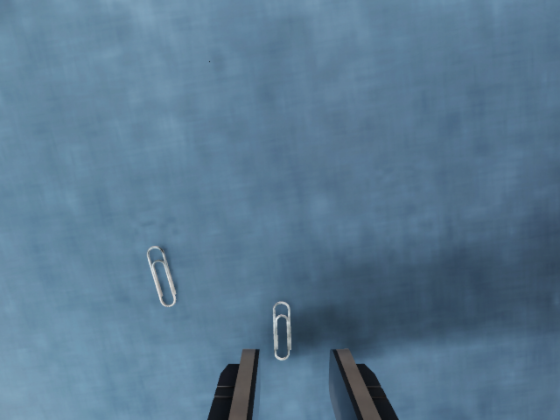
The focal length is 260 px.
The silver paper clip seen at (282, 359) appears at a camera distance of 4.6 inches.
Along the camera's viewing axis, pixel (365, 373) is 3.7 inches out.
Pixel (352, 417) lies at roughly 3.0 inches from the camera.
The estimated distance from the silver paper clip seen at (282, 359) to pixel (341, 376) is 1.5 inches.
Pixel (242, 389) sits 3.2 inches from the camera.
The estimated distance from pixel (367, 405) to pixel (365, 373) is 0.7 inches.
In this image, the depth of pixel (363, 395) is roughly 3.1 inches.
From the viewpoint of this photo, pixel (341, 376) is 3.5 inches away.
